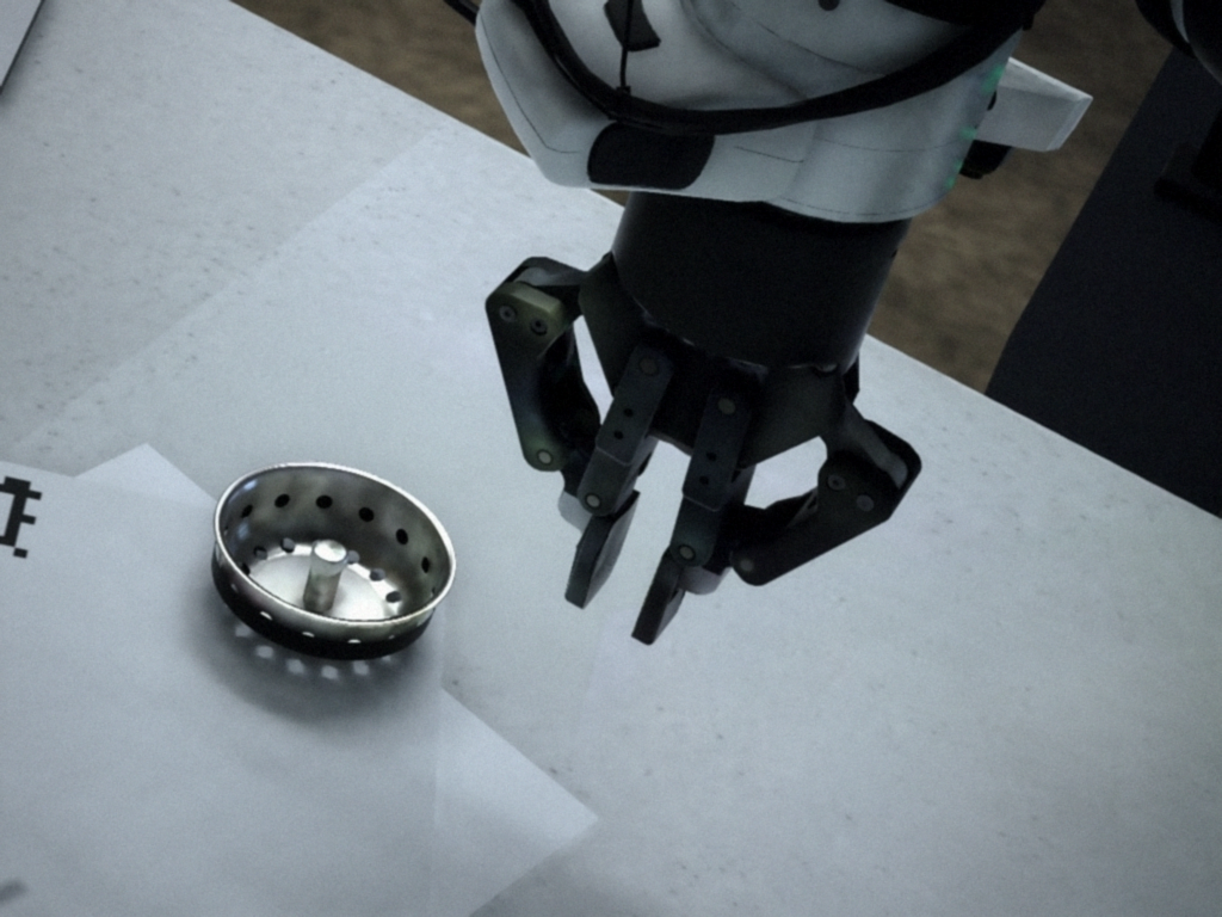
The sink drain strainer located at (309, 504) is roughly 7.8 centimeters across.
